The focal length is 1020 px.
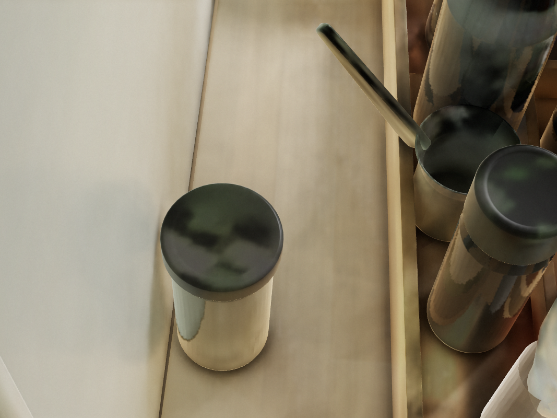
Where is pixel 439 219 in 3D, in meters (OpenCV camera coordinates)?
(0.080, 0.005, 0.503)

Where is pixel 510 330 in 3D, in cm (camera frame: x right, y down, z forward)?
(11.4, 6.0, 49.8)

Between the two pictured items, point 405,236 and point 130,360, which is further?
point 405,236

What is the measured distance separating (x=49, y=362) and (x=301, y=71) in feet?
1.271

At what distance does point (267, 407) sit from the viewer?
0.498 m

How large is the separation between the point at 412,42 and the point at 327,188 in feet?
0.366

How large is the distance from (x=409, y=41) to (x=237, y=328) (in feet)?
0.762

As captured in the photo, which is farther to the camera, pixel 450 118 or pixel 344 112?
pixel 344 112

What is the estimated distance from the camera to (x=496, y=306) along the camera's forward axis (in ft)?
1.448

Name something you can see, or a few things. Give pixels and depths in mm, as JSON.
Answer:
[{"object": "jar", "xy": [234, 302], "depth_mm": 434}]

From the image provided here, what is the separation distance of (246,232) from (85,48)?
19.0 cm

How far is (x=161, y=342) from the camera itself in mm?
479

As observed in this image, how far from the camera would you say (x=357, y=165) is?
56.9cm

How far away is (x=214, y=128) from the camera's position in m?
0.578

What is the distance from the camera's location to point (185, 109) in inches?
20.06

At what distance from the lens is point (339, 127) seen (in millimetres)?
581

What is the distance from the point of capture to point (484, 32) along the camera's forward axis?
45.2 centimetres

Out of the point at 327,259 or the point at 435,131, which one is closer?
the point at 435,131
